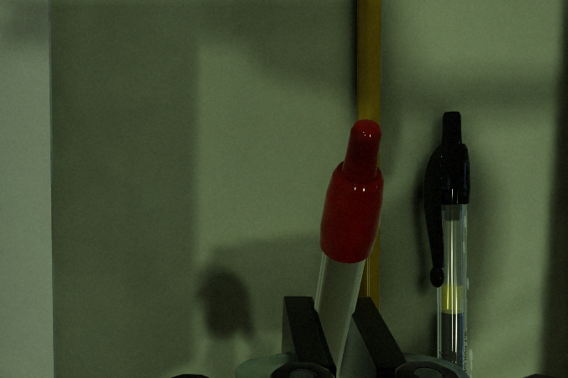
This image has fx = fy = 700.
**Question:** Sighting down the gripper, is the black pen seen at (443, 181) within 3 cm of that line?
**Answer:** no

**Question:** Sighting down the gripper, is the yellow pencil seen at (369, 111) within 4 cm of that line?
**Answer:** no

**Question:** Robot self-check: advance 9 cm in gripper direction; still short of the black pen seen at (443, 181)?
**Answer:** no

